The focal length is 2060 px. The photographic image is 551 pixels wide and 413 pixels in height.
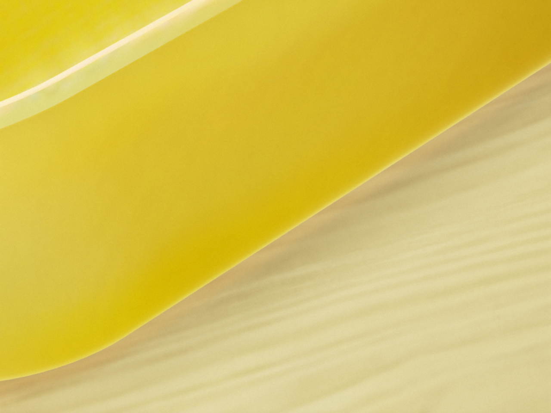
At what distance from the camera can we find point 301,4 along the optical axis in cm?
45.8

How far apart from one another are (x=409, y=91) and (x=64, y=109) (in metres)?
0.101

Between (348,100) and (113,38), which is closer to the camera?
(348,100)

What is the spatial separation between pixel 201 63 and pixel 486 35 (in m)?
0.090

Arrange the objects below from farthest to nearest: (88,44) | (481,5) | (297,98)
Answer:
(88,44), (481,5), (297,98)

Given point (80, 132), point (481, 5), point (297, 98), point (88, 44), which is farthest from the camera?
point (88, 44)

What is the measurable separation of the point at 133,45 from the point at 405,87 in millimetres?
85

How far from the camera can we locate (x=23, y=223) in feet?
1.416

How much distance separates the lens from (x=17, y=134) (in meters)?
0.421

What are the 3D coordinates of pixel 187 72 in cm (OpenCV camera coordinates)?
(-1.9, -2.9, 44.3)

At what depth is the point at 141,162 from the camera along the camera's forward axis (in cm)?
44.3

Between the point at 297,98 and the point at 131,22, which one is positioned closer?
the point at 297,98

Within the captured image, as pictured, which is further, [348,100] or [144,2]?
[144,2]

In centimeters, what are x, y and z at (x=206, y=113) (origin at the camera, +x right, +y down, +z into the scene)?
(-1.5, -2.0, 45.0)

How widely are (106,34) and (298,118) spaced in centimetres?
15.2

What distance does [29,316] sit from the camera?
444 mm

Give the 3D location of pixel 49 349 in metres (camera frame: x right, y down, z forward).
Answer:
(-0.049, 0.031, 0.449)

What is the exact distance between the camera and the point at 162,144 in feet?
1.460

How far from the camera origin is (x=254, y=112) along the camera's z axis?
0.460 meters

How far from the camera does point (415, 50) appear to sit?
48.8 cm

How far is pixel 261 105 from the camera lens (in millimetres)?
460

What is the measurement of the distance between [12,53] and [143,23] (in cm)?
4.4
